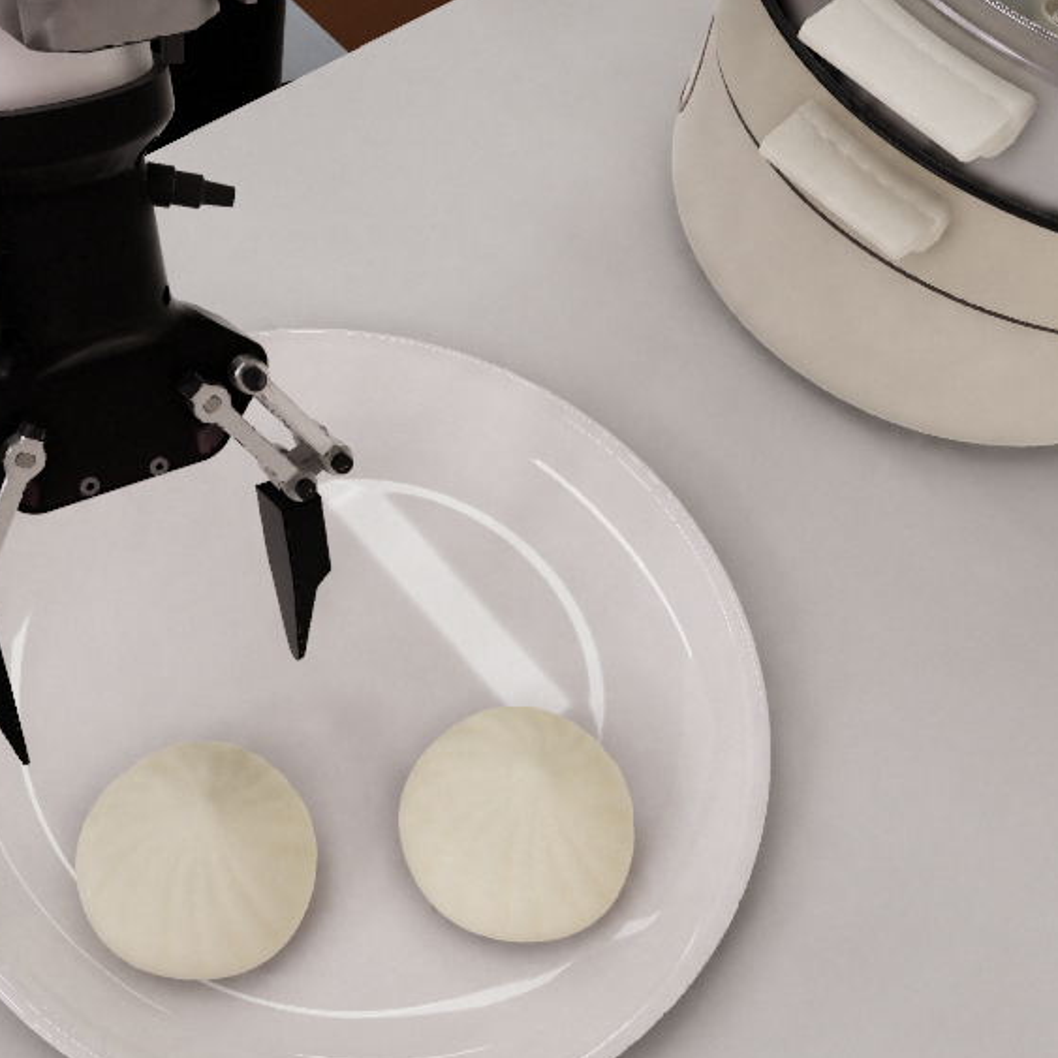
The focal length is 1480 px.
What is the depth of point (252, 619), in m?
0.56
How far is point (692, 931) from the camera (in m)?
0.51
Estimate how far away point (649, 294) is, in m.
0.70
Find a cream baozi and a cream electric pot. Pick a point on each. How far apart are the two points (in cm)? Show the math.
Cream baozi: at (542, 865), depth ≈ 48.6 cm
Cream electric pot: at (782, 297), depth ≈ 65.4 cm
Difference in the image plane ≈ 23.7 cm
Depth difference = 65.4 − 48.6 = 16.8 cm
Distance = √(difference in the image plane² + depth difference²) = √(23.7² + 16.8²) = 29.1 cm
